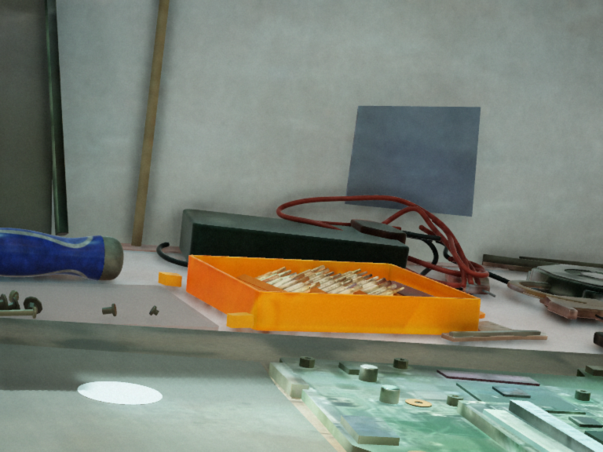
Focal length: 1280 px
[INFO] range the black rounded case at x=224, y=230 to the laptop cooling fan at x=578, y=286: 22.4 cm
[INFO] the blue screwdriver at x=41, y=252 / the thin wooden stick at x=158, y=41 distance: 19.7 cm
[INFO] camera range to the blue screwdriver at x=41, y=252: 62.9 cm
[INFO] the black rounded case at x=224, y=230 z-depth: 73.1 cm
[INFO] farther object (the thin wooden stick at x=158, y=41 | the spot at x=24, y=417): the thin wooden stick at x=158, y=41
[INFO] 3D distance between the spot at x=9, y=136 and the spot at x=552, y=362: 31.2 cm
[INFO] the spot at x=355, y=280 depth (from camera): 68.3 cm
